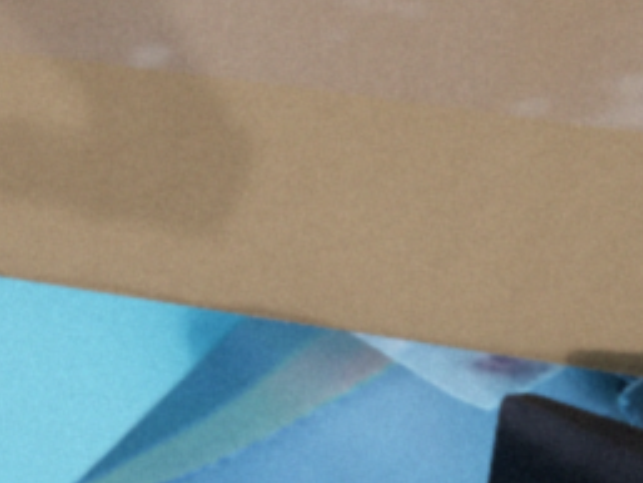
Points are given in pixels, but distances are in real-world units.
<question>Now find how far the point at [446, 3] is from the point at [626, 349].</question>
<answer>approximately 0.046 m</answer>
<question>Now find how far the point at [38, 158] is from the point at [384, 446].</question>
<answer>approximately 0.338 m</answer>
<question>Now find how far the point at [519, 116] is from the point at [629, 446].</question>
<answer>approximately 0.041 m</answer>
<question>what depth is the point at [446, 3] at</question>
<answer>approximately 0.098 m</answer>
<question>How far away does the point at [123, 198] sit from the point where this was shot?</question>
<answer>approximately 0.116 m</answer>
